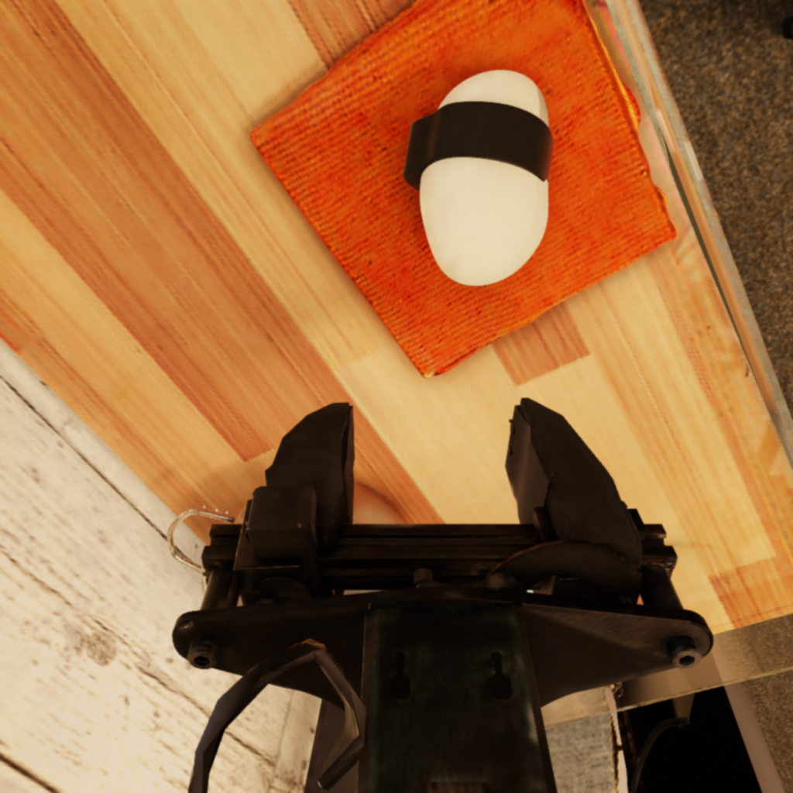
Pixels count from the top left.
Question: Tell me whether the jaws would still fall short of the surface at <234, 79> once pushed 6 centimeters along their axis. (yes/no)
Answer: yes

Question: how far r the fingers from the surface at <690, 308>
Answer: approx 11.5 centimeters

Question: Give me the depth of the surface at <764, 430>.
Answer: Approximately 25.8 centimeters.

Question: can u tell if the surface at <234, 79> is left or right of gripper
Answer: Left for the surface at <234, 79>.

Question: distance left right from fingers to the surface at <764, 430>?
Answer: Roughly 13.2 centimeters right for the surface at <764, 430>.

